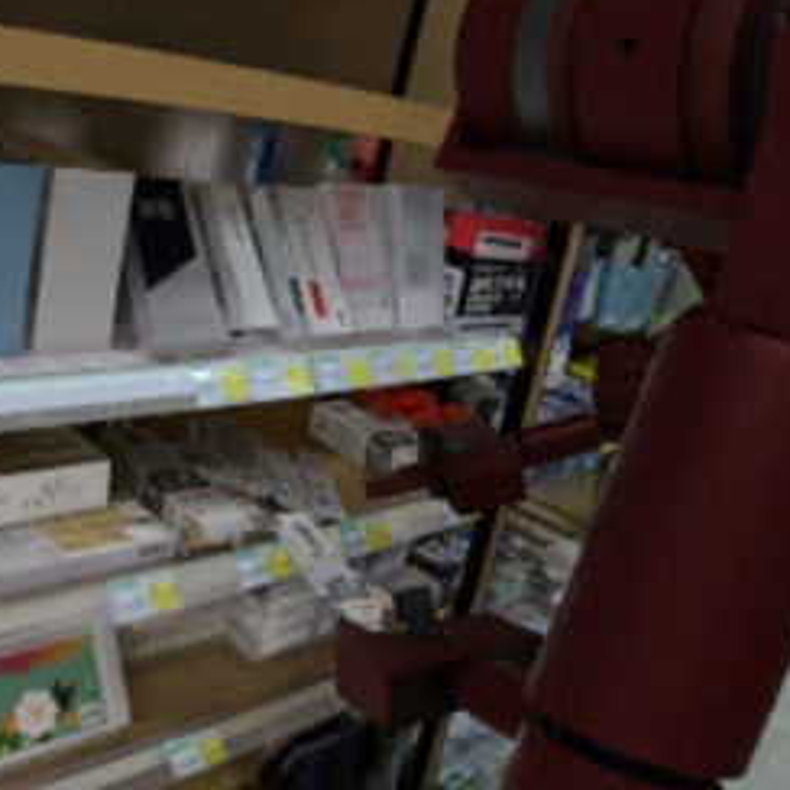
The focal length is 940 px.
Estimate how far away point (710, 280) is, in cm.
116.4
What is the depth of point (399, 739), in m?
1.247
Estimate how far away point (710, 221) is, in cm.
29.8
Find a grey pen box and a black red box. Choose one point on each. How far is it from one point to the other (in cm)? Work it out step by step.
Grey pen box: pixel (169, 257), depth ~ 78.2 cm
Black red box: pixel (471, 250), depth ~ 105.4 cm
Offset in the image plane ~ 25.8 cm
Depth offset = 105.4 - 78.2 = 27.2 cm
Total distance = sqrt(offset in the image plane**2 + depth offset**2) = sqrt(25.8**2 + 27.2**2) = 37.5 cm
